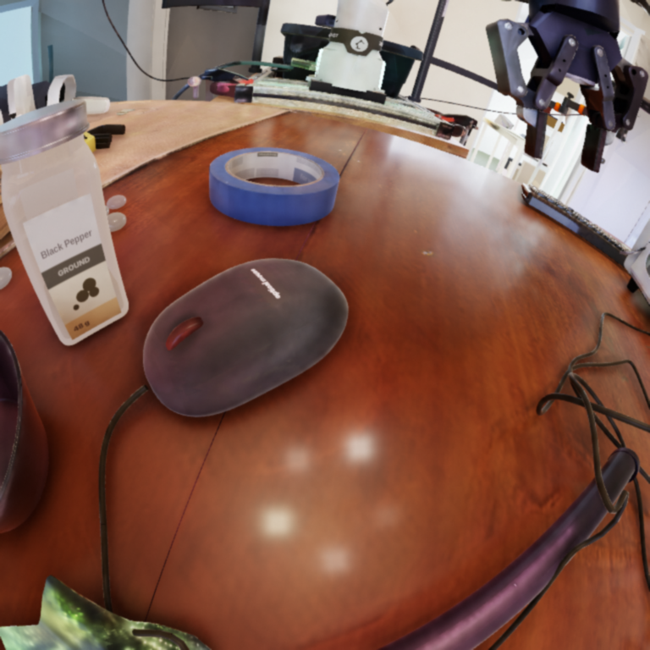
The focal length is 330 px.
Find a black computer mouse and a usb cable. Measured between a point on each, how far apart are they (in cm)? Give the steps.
Black computer mouse: pixel (190, 340), depth ≈ 11.8 cm
Usb cable: pixel (553, 396), depth ≈ 12.4 cm
Gap across the image ≈ 16.1 cm
Depth gap = 12.4 − 11.8 = 0.6 cm
Distance = √(gap across the image² + depth gap²) = √(16.1² + 0.6²) = 16.1 cm
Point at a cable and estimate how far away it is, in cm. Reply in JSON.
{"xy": [614, 509], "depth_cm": 6.2}
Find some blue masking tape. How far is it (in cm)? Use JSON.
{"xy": [319, 179], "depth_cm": 23.5}
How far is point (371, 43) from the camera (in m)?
0.50
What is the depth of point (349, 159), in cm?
36.4
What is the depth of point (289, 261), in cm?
15.7
